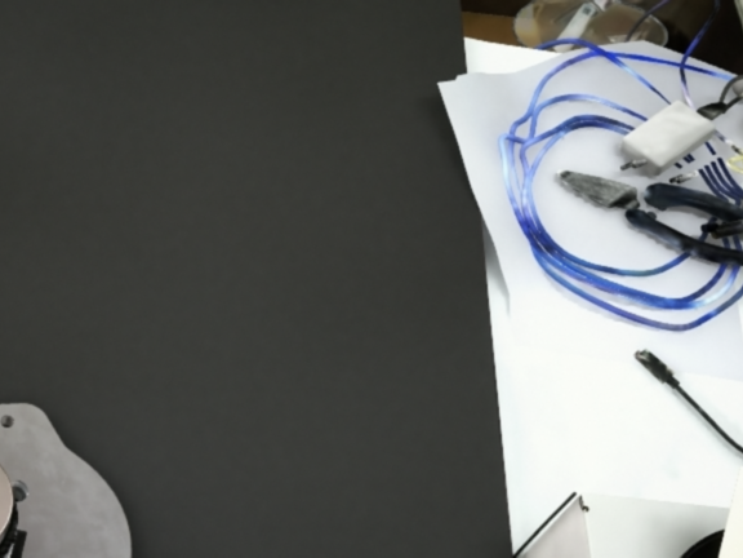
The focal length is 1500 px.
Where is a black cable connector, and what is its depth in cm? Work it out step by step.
Location: (648, 362)
Endpoints: (641, 351), (742, 453)
Size in the image = sqrt((742 - 641)^2 + (453 - 351)^2) = 144 px
Physical size: about 10.3 cm
Distance from the camera = focal length * physical size / size in the image = 1500 * 10.3 / 144 = 107.3 cm
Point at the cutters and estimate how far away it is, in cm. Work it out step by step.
Location: (623, 199)
Endpoints: (572, 171), (737, 265)
Size in the image = sqrt((737 - 572)^2 + (265 - 171)^2) = 190 px
Physical size: about 14.8 cm
Distance from the camera = focal length * physical size / size in the image = 1500 * 14.8 / 190 = 116.8 cm
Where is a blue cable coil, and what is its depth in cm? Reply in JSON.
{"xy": [623, 289], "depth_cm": 113.7}
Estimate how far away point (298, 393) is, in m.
0.999
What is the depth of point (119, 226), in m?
1.035
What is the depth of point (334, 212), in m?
1.088
